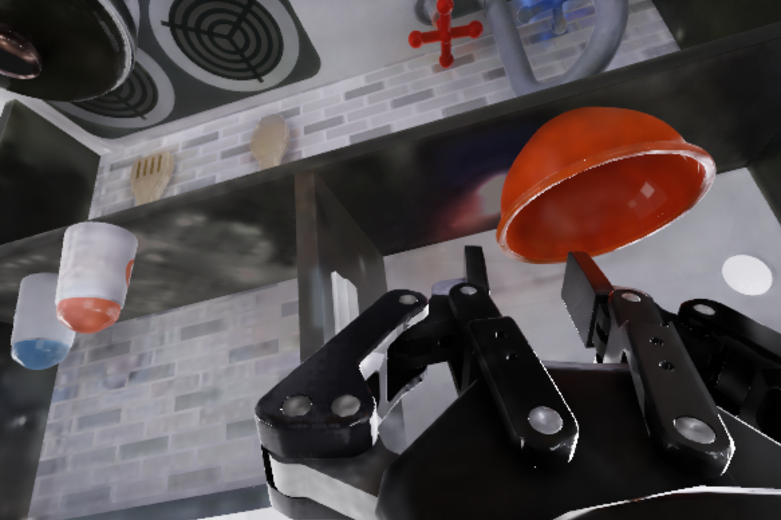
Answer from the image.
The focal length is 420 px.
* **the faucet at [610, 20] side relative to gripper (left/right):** right
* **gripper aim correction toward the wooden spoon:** left: 0.20 m / up: 0.02 m
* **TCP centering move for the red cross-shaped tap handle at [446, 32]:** left: 0.03 m / up: 0.10 m
